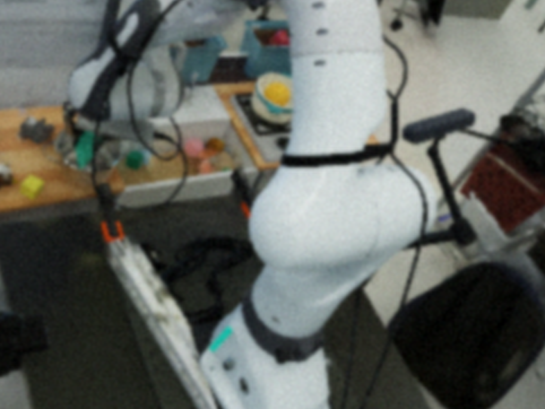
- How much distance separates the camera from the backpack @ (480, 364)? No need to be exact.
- roughly 2.0 m
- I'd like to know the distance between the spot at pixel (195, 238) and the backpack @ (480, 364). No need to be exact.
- roughly 1.1 m
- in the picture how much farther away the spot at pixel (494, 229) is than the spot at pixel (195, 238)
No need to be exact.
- roughly 1.0 m
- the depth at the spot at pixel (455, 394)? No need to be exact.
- roughly 2.0 m
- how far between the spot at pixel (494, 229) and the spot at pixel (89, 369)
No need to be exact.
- roughly 1.6 m
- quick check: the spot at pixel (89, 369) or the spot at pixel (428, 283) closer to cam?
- the spot at pixel (89, 369)
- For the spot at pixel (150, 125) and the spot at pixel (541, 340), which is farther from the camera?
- the spot at pixel (541, 340)
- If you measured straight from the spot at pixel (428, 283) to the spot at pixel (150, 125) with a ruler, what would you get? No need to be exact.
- roughly 1.4 m
